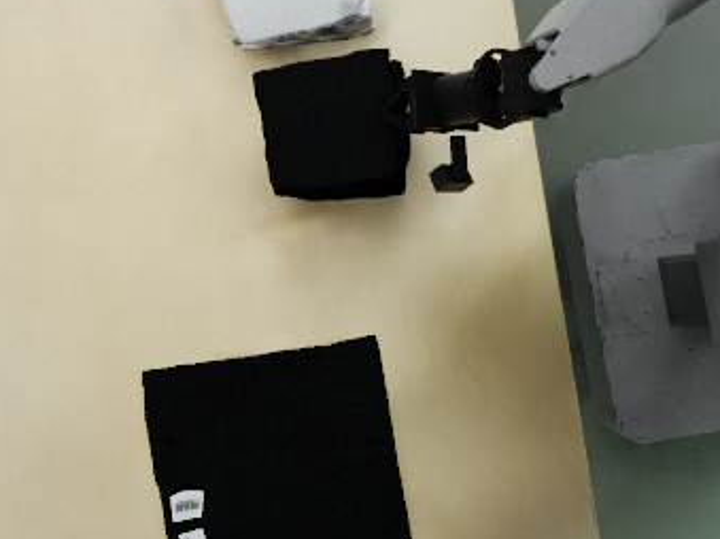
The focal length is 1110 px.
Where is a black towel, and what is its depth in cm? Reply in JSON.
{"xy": [281, 480], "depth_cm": 143.9}
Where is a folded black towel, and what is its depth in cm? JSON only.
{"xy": [349, 132], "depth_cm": 132.7}
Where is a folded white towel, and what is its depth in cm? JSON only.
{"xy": [266, 1], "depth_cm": 143.0}
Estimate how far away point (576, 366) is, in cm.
218.6
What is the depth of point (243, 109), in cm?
150.0
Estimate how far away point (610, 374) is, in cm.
194.0
